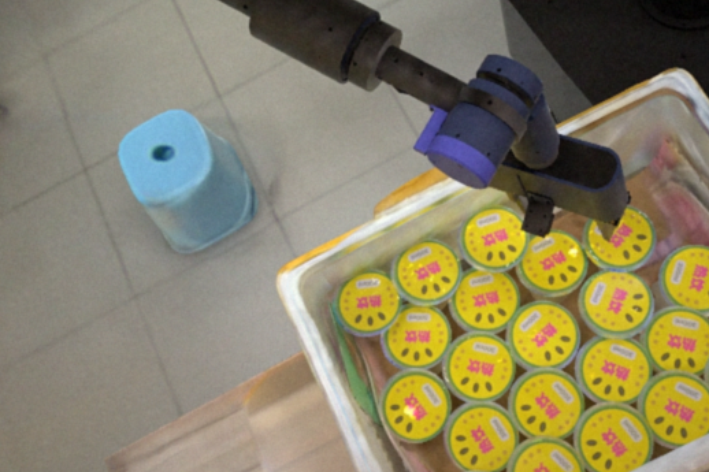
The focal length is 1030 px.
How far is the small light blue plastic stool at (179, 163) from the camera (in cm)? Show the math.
Real size ≈ 33.6 cm
Opposite edges: (153, 117), (222, 239)
Size in the image = sqrt((222 - 153)^2 + (239 - 117)^2) = 140 px
Depth = focal length * real size / size in the image = 1030 * 33.6 / 140 = 247.2 cm
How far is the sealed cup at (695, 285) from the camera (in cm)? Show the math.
Real size ≈ 8.4 cm
Opposite edges: (689, 307), (708, 246)
Size in the image = sqrt((708 - 689)^2 + (307 - 246)^2) = 64 px
Depth = focal length * real size / size in the image = 1030 * 8.4 / 64 = 135.2 cm
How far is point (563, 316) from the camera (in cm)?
131.5
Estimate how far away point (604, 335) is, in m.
1.293
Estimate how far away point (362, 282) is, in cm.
137.7
